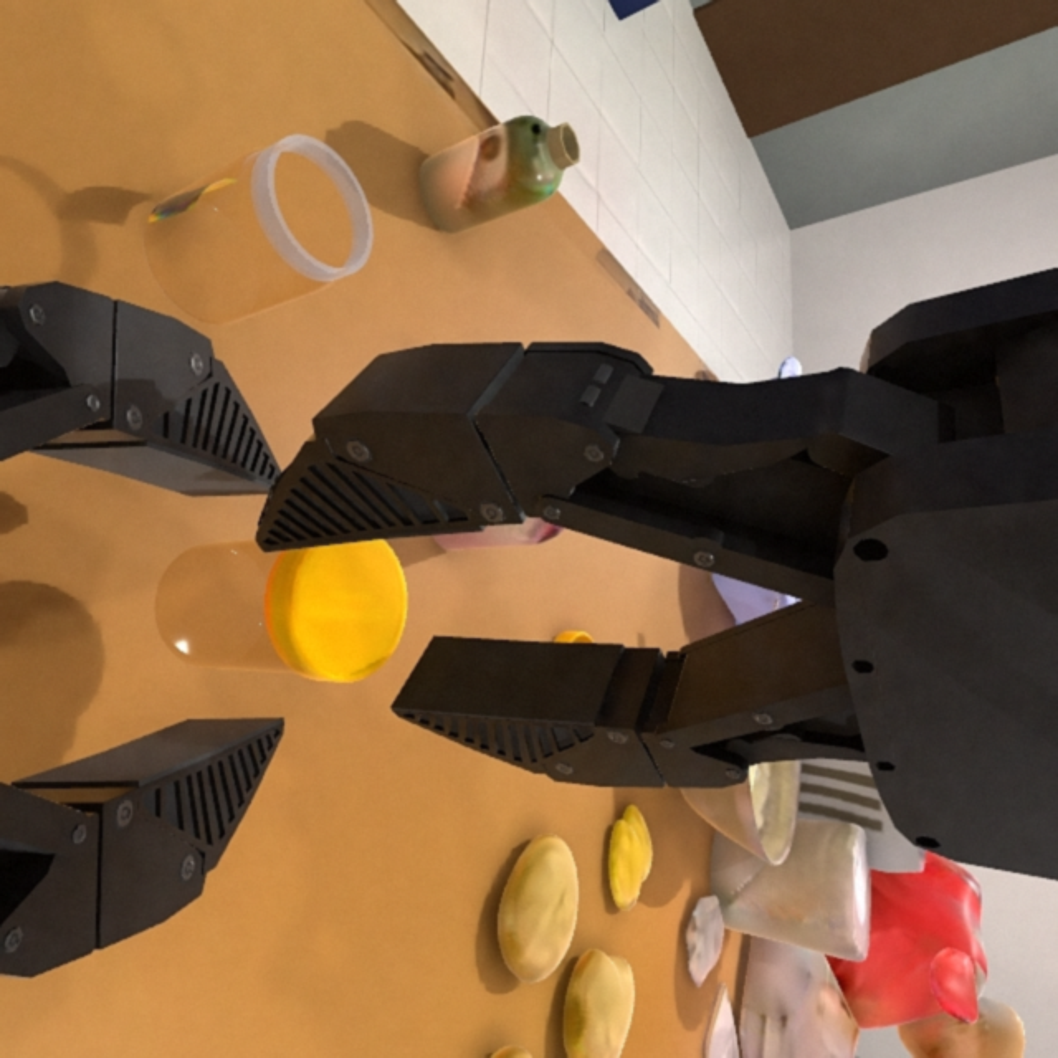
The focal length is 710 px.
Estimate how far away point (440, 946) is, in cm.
31.7
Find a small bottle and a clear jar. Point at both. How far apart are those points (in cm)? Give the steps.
Small bottle: at (491, 174), depth ≈ 32.0 cm
Clear jar: at (238, 240), depth ≈ 20.0 cm
Difference across the image ≈ 10.2 cm
Depth difference = 32.0 - 20.0 = 12.0 cm
Straight-line distance = sqrt(difference across the image^2 + depth difference^2) = sqrt(10.2^2 + 12.0^2) = 15.7 cm
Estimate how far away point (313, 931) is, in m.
0.26
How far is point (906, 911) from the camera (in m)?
0.69
